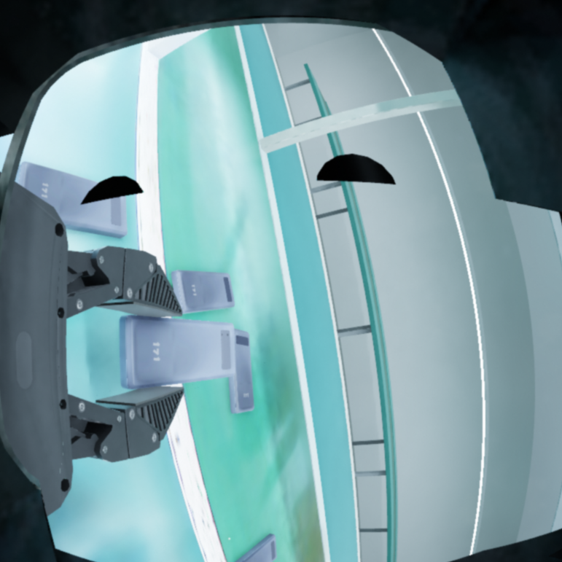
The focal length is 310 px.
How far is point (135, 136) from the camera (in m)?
0.283
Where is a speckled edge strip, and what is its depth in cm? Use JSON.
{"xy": [153, 243], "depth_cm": 30.0}
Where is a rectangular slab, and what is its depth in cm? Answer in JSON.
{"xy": [162, 358], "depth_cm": 20.2}
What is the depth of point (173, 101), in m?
0.356
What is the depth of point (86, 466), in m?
0.190
